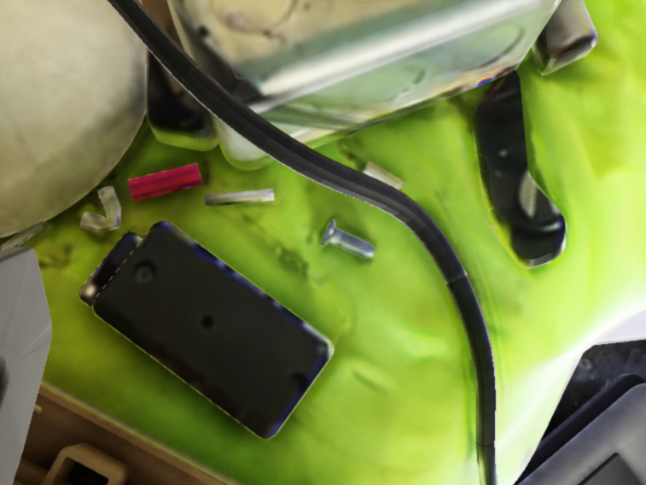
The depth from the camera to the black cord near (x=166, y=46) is 171 millimetres.
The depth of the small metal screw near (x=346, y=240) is 219 millimetres.
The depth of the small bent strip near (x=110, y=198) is 219 millimetres.
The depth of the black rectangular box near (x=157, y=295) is 197 millimetres.
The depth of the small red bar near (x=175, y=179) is 218 millimetres.
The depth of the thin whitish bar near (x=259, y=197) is 222 millimetres.
